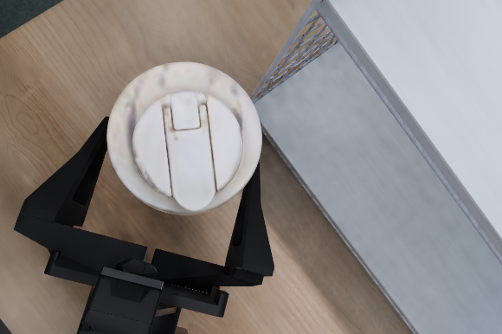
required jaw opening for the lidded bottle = 0.080 m
